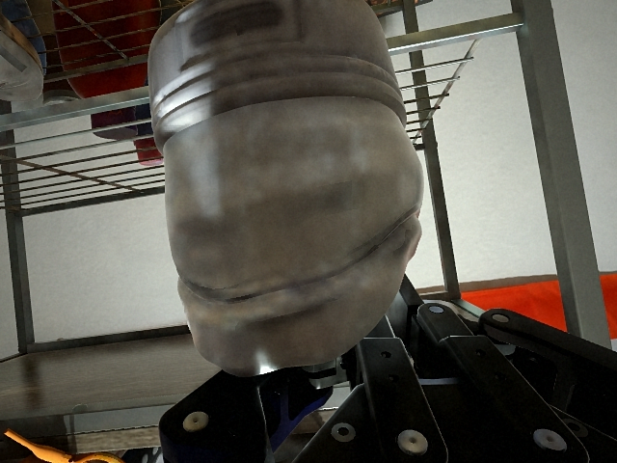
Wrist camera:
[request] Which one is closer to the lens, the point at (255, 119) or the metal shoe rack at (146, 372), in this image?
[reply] the point at (255, 119)
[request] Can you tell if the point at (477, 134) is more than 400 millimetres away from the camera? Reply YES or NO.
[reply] YES
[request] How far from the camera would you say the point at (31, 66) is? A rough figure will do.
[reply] about 46 centimetres
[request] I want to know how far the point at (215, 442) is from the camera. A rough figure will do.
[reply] about 8 centimetres
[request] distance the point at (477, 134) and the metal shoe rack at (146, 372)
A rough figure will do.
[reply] about 80 centimetres
